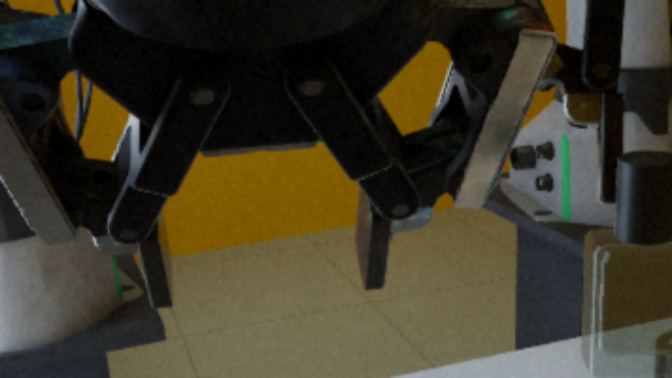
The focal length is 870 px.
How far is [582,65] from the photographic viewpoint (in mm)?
312

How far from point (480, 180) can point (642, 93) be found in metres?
0.549

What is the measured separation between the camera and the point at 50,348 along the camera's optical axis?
591mm

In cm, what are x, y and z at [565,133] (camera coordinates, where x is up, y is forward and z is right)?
(4.7, 78.0, 19.7)

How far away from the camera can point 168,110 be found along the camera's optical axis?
202 mm

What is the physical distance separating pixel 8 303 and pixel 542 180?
0.481 m

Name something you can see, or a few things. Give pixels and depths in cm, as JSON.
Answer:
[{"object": "square bottle", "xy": [654, 310], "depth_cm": 30.6}]

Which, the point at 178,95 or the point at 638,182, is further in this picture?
the point at 638,182

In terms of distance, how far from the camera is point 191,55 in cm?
19.8

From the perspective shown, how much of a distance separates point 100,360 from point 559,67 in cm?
47.9

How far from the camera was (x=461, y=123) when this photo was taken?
0.250 metres

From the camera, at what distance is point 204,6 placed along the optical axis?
15.8 cm

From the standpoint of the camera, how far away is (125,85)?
0.201 metres

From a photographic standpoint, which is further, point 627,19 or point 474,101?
point 627,19

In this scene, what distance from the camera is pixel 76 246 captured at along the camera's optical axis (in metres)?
0.618

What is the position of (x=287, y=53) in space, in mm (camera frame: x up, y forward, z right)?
(31, 201, -11)

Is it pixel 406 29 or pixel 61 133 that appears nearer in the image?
pixel 406 29

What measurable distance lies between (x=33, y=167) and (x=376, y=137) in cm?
8.6
